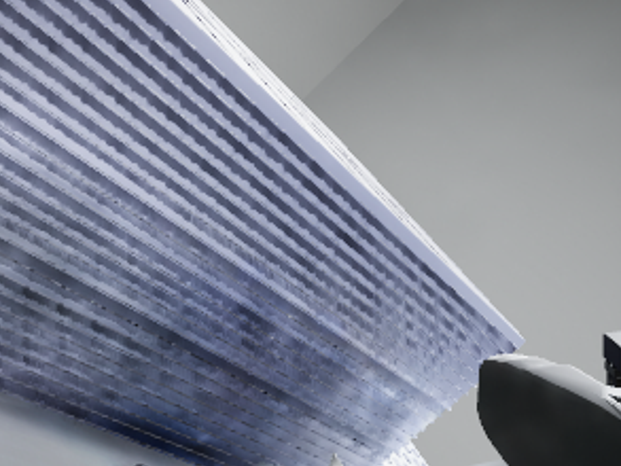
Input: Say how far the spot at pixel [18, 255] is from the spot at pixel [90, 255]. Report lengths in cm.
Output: 3.7
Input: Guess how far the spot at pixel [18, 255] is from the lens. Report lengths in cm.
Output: 39.9
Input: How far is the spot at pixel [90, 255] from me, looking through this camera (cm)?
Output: 42.0
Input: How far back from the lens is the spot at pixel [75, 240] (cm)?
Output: 41.1
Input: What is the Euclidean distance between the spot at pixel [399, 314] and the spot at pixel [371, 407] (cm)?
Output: 9.5
